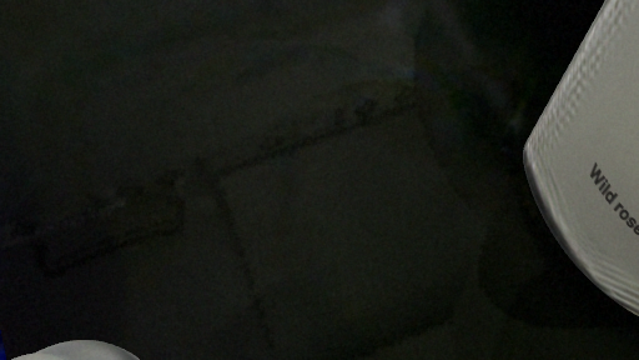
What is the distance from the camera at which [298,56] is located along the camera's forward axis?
0.780 ft

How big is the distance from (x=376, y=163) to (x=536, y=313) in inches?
2.50

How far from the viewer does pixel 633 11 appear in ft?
0.46

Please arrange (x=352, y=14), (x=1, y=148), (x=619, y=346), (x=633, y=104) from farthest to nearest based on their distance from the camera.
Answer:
(x=352, y=14) → (x=1, y=148) → (x=619, y=346) → (x=633, y=104)

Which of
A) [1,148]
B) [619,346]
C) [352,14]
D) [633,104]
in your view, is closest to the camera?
[633,104]

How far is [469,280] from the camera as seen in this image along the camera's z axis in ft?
0.66

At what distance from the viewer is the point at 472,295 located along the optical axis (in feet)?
0.66

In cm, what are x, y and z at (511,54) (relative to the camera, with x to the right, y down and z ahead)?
(6.3, -4.1, 23.6)

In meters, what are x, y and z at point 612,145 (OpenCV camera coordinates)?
(0.064, -0.008, 0.157)

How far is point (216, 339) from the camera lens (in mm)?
197

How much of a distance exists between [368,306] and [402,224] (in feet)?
0.09

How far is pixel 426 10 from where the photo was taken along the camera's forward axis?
0.24 meters

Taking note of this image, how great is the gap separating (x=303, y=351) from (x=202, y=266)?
0.125 ft

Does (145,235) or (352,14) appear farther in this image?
(352,14)

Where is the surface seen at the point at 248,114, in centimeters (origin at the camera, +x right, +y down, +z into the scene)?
(-2.3, -2.1, 22.8)

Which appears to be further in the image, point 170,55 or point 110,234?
point 170,55

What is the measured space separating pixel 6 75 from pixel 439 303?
0.16 m

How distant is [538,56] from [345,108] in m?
0.07

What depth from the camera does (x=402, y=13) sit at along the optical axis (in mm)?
245

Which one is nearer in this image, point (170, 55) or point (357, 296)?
point (357, 296)

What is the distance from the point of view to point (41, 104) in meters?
0.23

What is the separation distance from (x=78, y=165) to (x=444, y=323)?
0.12m

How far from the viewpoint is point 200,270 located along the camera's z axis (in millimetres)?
205
